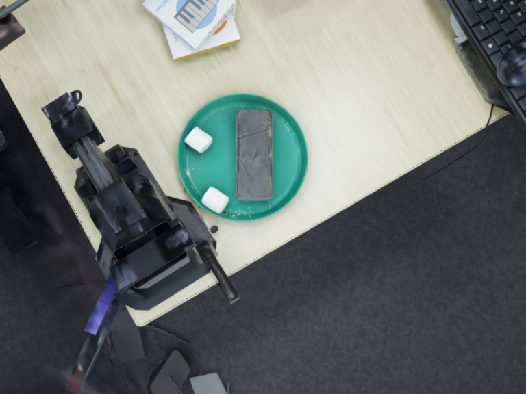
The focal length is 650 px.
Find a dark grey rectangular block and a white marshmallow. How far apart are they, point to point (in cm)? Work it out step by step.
Dark grey rectangular block: at (259, 146), depth ≈ 90.7 cm
White marshmallow: at (201, 141), depth ≈ 90.5 cm
Gap across the image ≈ 8.2 cm
Depth gap = 90.7 - 90.5 = 0.2 cm
Straight-line distance = sqrt(gap across the image^2 + depth gap^2) = sqrt(8.2^2 + 0.2^2) = 8.2 cm
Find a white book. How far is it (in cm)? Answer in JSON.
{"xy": [229, 29], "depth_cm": 94.0}
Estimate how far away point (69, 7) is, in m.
0.963
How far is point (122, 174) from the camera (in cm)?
90.1
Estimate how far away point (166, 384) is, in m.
1.584
